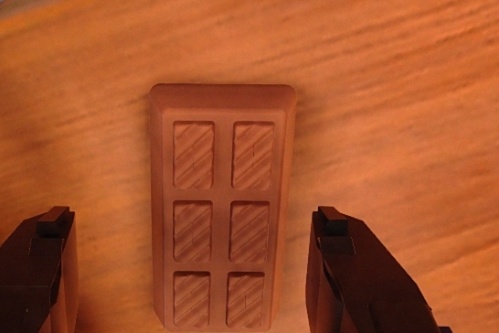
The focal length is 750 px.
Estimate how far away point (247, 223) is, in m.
0.179
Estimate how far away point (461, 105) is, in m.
0.179
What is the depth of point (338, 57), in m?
0.173
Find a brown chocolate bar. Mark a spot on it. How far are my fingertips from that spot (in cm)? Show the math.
Where the fingertips would meet: at (191, 258), depth ≈ 17.1 cm
Brown chocolate bar: at (202, 268), depth ≈ 18.8 cm
Forward = object depth - fingertip depth = 18.8 - 17.1 = 1.7 cm
Right of the fingertips ≈ 0.3 cm
Down from the fingertips ≈ 0.4 cm
Distance = √(forward² + right² + down²) = √(1.7² + 0.3² + 0.4²) = 1.8 cm
